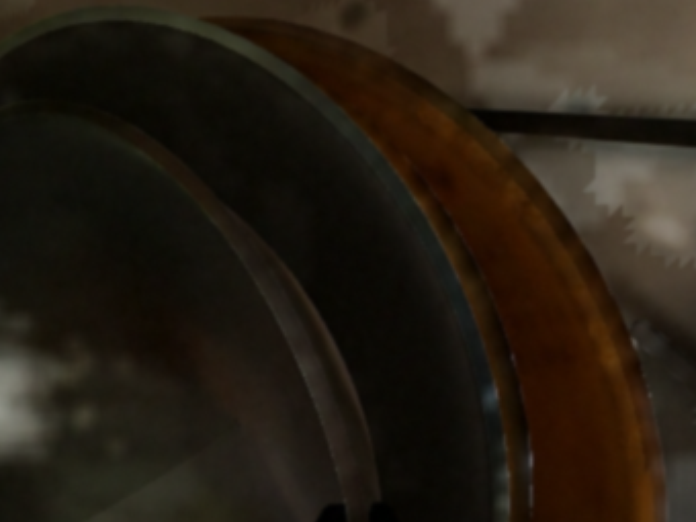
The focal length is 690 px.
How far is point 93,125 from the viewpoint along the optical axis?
0.373ft

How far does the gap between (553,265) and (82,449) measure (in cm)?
13.6

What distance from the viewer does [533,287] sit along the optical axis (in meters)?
0.143

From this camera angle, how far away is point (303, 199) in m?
0.164

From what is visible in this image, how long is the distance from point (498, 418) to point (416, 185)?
0.136 ft

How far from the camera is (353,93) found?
146 mm

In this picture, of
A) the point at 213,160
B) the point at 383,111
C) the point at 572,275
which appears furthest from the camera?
the point at 213,160

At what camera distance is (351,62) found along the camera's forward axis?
0.137 m

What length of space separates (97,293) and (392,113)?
0.088 meters

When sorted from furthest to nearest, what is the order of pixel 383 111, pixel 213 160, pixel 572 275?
pixel 213 160 → pixel 383 111 → pixel 572 275

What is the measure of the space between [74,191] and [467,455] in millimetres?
100

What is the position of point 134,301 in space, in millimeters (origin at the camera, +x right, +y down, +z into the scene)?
(-54, 10, 174)

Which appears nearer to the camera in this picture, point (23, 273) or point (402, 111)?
point (402, 111)

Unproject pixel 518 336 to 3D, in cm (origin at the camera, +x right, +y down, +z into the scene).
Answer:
(4.0, 1.8, 16.0)

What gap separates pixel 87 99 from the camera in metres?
0.162

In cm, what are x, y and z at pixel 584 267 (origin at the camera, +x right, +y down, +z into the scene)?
(4.1, 0.1, 12.0)

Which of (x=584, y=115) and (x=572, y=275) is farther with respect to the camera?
(x=584, y=115)

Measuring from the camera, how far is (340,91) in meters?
0.148

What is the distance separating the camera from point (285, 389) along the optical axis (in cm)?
15.6

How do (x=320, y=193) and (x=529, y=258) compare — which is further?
(x=320, y=193)

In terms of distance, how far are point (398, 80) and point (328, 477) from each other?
8.2 cm

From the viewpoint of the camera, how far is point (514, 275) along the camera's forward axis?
0.149 metres
